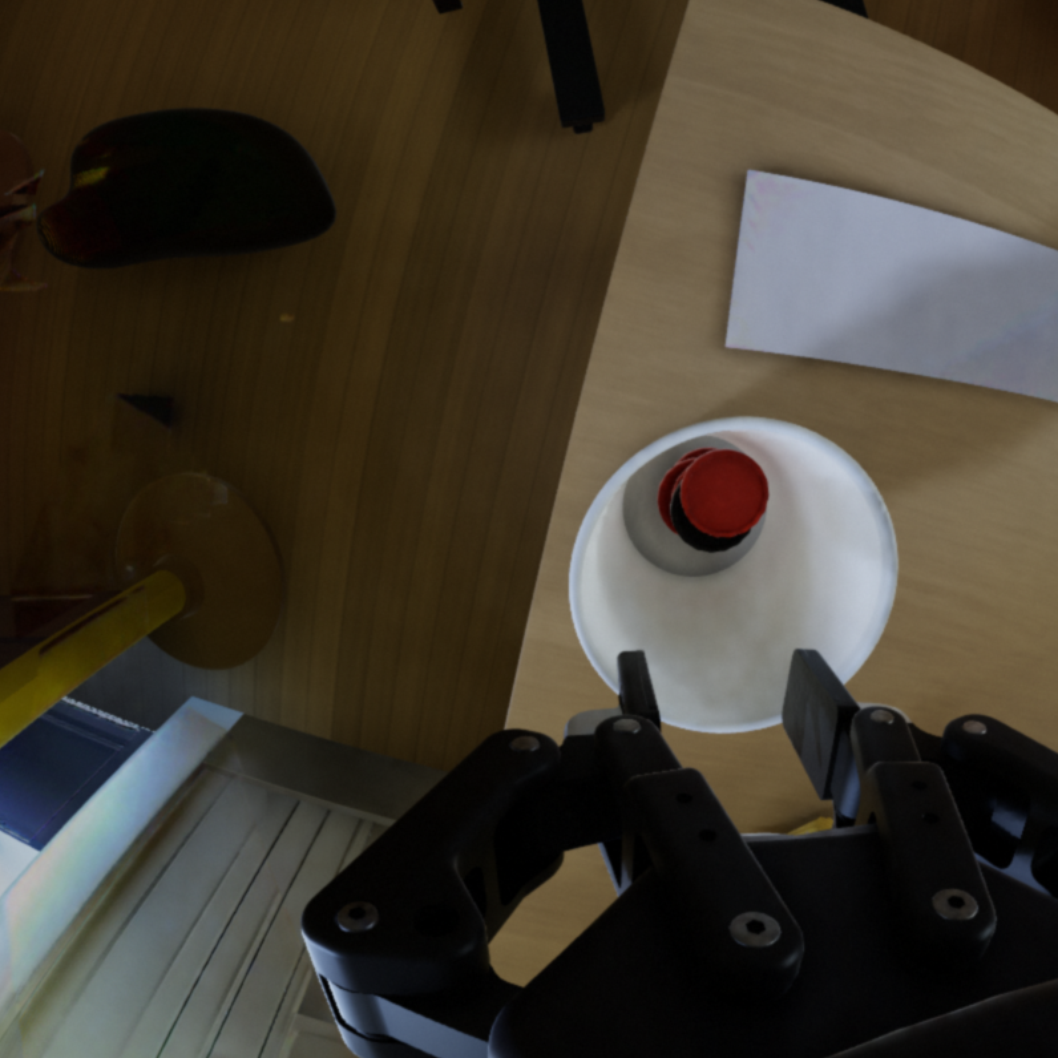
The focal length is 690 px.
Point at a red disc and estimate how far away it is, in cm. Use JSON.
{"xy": [711, 497], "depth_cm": 24.6}
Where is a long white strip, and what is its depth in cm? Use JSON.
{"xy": [932, 286], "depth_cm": 25.7}
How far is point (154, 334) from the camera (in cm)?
92.1
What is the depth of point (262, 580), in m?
1.017
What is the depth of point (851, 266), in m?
0.254
